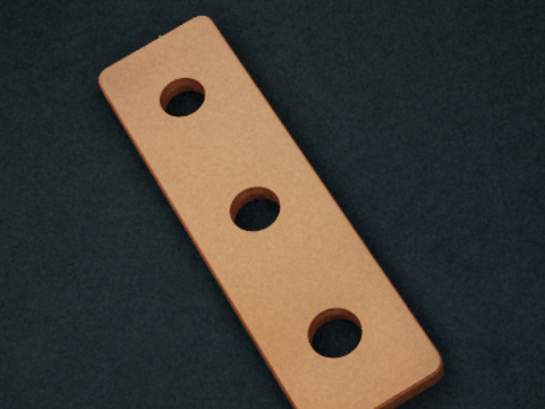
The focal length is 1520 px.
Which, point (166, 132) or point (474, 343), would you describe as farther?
point (166, 132)

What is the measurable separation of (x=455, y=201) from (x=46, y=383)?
3.86 inches

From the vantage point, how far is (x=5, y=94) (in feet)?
1.222

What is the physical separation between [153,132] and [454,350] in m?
0.087

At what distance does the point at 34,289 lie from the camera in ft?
1.128

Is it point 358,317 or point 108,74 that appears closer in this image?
point 358,317

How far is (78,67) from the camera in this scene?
37.3cm

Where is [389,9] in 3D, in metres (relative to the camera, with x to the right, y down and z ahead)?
(0.028, -0.047, 0.365)

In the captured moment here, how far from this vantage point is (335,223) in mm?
331

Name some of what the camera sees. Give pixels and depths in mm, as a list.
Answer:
- orange strip [277, 309]: 323 mm

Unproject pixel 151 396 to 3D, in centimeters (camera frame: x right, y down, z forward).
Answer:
(-2.6, 4.1, 32.6)

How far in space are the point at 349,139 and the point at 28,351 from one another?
8.7cm

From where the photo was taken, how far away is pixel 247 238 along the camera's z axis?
1.093 ft

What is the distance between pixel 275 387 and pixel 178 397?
0.068 feet

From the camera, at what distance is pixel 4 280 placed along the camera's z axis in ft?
1.137

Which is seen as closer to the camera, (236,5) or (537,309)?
(537,309)

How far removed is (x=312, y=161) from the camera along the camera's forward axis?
34.7cm

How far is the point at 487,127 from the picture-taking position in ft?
1.128
